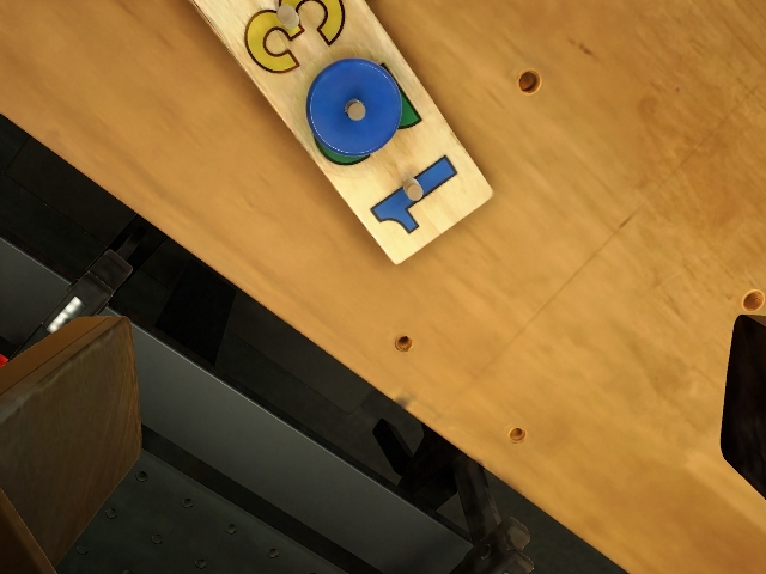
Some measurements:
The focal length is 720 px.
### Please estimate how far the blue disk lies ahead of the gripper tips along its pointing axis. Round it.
18 cm

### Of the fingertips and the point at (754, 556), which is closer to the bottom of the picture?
The point at (754, 556)

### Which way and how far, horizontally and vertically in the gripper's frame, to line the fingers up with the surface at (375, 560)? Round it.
1 cm left and 20 cm down

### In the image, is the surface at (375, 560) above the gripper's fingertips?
No

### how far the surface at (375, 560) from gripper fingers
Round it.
30 cm

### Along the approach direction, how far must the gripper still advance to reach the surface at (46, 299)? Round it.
20 cm

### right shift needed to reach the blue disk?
No

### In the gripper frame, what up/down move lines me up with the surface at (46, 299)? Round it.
4 cm down

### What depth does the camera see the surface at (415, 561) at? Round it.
39 cm

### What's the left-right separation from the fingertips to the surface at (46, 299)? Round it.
16 cm left

